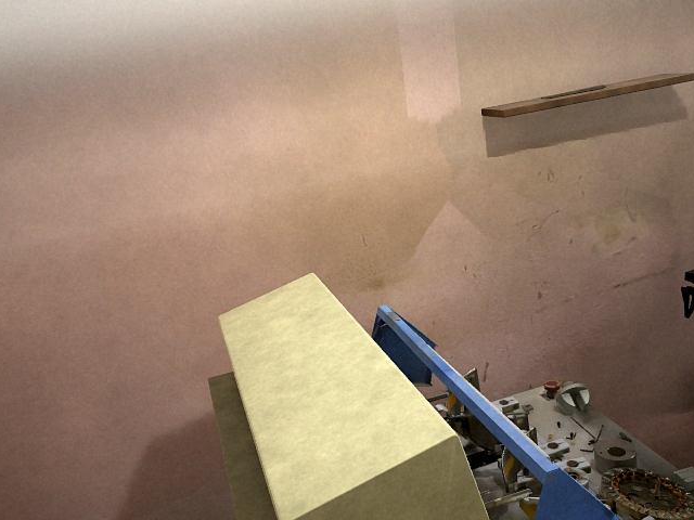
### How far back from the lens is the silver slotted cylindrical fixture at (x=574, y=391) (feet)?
5.2

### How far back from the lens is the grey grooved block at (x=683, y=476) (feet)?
4.2

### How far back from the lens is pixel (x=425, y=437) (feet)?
2.7

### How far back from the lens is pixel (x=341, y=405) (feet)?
3.1

